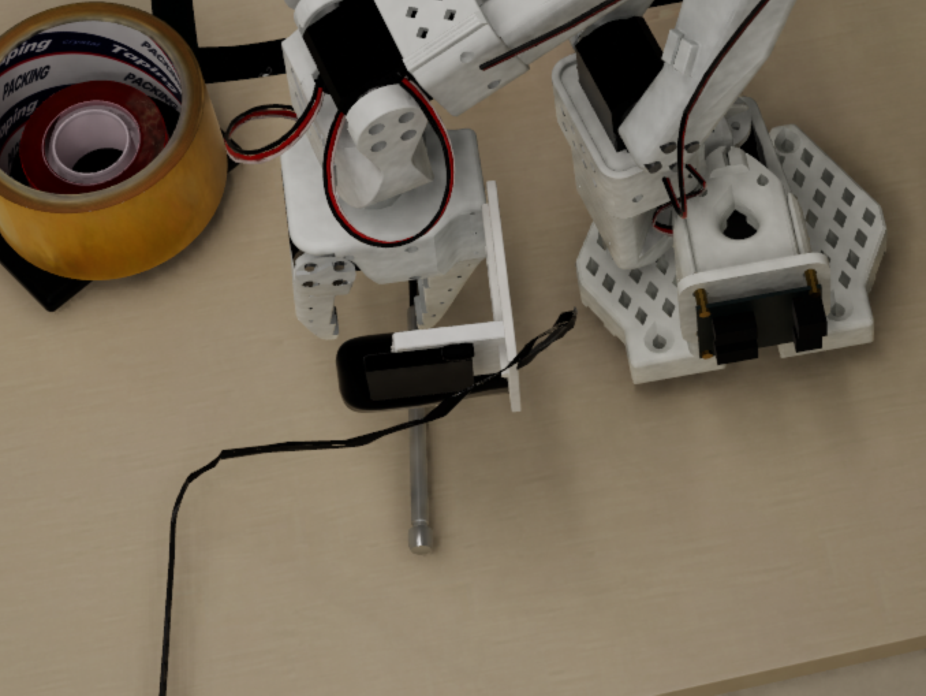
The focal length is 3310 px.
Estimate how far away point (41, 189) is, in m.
1.210
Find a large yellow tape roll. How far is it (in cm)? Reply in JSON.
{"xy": [105, 237], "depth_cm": 119.4}
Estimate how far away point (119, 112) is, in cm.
122.8
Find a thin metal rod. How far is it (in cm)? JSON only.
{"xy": [417, 480], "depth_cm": 116.7}
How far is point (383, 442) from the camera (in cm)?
118.4
